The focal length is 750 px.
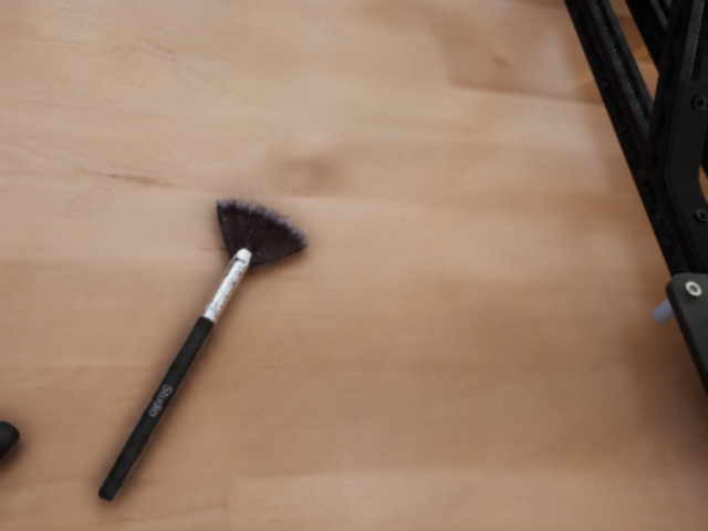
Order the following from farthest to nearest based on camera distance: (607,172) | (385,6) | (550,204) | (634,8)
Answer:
(634,8) > (385,6) > (607,172) > (550,204)

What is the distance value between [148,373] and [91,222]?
0.079 meters

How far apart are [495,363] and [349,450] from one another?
0.087 metres

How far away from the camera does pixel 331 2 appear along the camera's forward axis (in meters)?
0.469

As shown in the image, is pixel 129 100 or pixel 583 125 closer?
pixel 129 100

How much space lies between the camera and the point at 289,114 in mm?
407

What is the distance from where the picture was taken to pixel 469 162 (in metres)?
0.423

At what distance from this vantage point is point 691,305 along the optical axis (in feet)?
1.216

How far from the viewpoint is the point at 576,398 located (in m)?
0.355

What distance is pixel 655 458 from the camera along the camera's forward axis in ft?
1.141

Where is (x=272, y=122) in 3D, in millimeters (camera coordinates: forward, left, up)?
(401, 44, 77)

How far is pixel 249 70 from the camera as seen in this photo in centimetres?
41.8

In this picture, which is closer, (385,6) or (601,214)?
(601,214)

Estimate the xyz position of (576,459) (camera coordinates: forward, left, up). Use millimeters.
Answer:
(337, -101, -88)

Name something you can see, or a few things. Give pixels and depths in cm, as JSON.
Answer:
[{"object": "black fan brush", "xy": [258, 233], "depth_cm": 35.0}]

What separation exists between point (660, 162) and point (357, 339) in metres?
0.215

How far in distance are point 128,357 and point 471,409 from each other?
0.496ft

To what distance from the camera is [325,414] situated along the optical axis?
1.041ft
